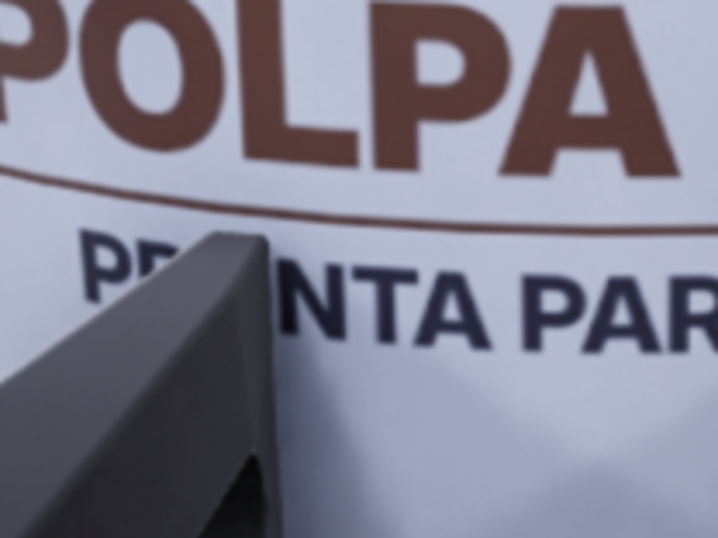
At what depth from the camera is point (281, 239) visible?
11.9 cm

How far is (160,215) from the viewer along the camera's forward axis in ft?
0.40

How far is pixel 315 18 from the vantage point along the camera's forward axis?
114 millimetres

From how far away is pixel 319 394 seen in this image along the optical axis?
0.12 metres

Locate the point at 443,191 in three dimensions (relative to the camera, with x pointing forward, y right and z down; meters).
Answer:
(0.115, 0.004, -0.004)

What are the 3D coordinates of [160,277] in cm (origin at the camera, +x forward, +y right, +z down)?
(11.2, -1.0, 0.0)

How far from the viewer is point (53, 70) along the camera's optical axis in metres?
0.12

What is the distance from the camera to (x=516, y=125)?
4.46 inches

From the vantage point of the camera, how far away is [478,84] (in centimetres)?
11.3

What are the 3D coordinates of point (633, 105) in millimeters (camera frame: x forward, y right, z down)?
(112, 14, -8)

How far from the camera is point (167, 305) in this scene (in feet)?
0.35

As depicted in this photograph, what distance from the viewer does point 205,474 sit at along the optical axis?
105 mm
